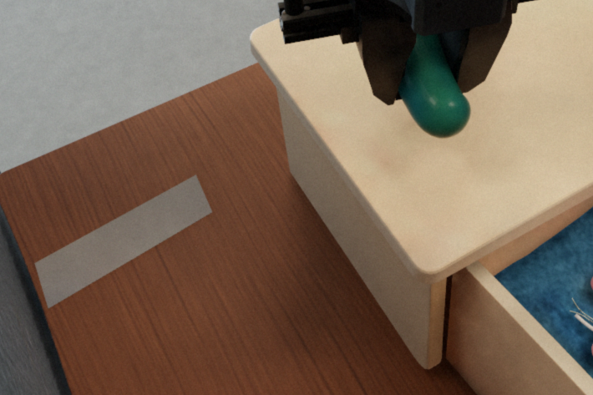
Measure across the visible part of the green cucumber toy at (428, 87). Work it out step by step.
True size ≈ 2.0 cm
Edges: (402, 100), (453, 76)
Size in pixels = √((453 - 402)² + (100 - 76)²) = 56 px
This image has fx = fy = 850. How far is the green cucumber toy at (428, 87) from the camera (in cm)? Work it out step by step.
Distance = focal length × true size / size in pixels = 850 × 2.0 / 56 = 30.4 cm
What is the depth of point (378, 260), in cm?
37.0
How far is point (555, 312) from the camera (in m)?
0.334
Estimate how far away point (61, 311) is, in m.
0.409
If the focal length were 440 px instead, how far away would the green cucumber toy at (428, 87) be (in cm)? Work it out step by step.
Distance = focal length × true size / size in pixels = 440 × 2.0 / 56 = 15.7 cm
